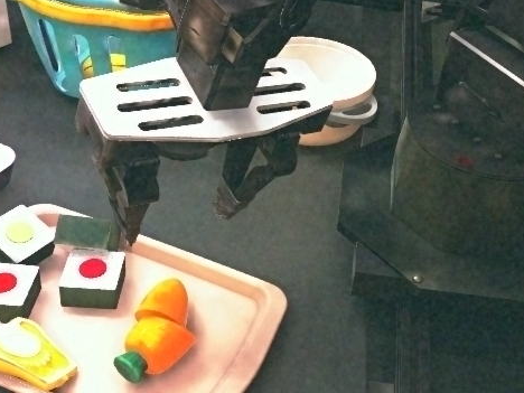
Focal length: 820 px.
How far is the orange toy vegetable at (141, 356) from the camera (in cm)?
48.1
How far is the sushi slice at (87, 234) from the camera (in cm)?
58.9
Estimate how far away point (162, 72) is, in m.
0.467
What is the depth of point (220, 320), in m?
0.562
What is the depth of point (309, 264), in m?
0.623
